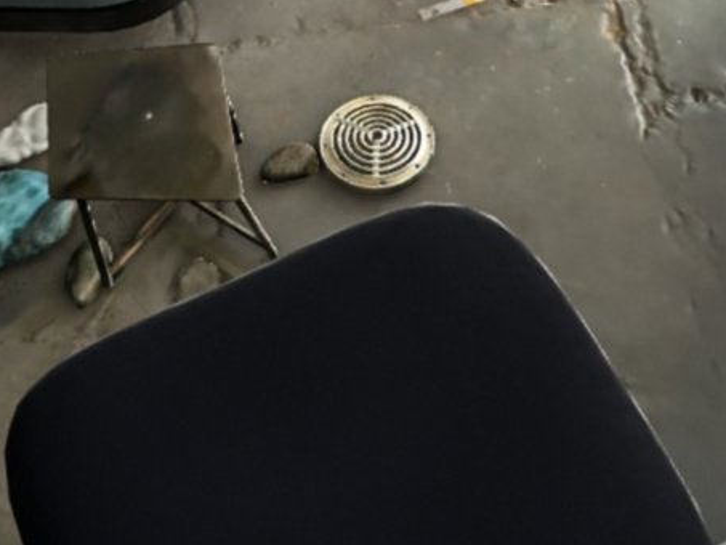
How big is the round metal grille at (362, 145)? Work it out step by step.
Physical span: about 14.6 cm
Edges: (319, 145), (434, 145)
Span in the image = 434 - 319 = 115 px
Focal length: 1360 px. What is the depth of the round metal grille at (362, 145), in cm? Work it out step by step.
Distance from the camera = focal length * physical span / span in the image = 1360 * 14.6 / 115 = 172.7 cm
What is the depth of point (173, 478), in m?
1.014
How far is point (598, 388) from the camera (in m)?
1.042
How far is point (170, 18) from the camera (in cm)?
189.4
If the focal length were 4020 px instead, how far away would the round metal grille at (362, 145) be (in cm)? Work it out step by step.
Distance from the camera = focal length * physical span / span in the image = 4020 * 14.6 / 115 = 510.4 cm
